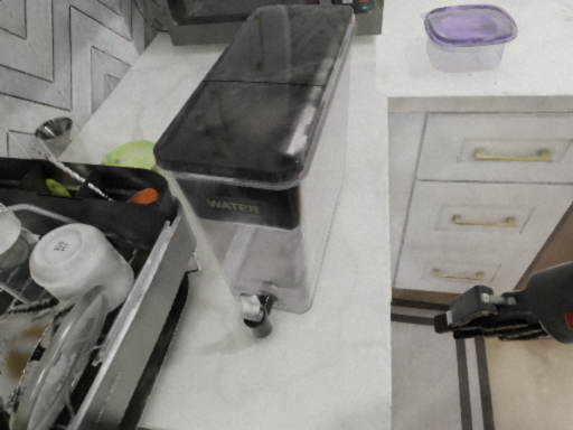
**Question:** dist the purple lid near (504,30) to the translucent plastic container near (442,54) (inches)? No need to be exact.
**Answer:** 5 inches.

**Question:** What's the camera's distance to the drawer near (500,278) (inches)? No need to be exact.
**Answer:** 48 inches.

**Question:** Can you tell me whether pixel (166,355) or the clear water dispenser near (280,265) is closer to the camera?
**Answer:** The clear water dispenser near (280,265).

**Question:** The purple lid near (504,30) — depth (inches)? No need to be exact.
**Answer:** 30 inches.

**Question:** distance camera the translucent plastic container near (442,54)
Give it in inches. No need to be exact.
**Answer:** 31 inches.

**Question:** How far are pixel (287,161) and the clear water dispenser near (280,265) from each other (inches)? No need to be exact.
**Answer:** 6 inches.

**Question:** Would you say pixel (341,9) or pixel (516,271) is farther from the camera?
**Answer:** Pixel (516,271).

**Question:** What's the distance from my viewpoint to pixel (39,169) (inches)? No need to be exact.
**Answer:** 19 inches.

